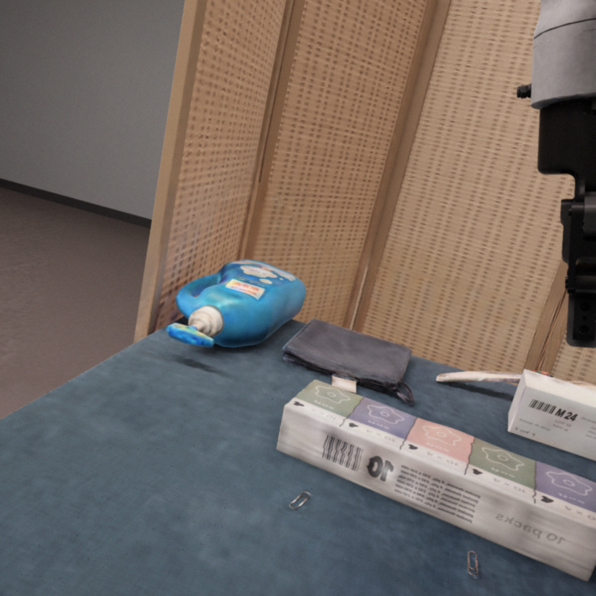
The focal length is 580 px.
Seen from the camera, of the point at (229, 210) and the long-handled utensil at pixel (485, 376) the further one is the point at (229, 210).
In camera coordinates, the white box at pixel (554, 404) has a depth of 26 inches.
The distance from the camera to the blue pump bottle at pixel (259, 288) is 30 inches.
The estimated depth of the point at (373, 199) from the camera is 61 inches.
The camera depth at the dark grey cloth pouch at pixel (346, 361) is 29 inches.
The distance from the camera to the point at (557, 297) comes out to 55 inches.
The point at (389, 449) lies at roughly 19 inches from the camera.
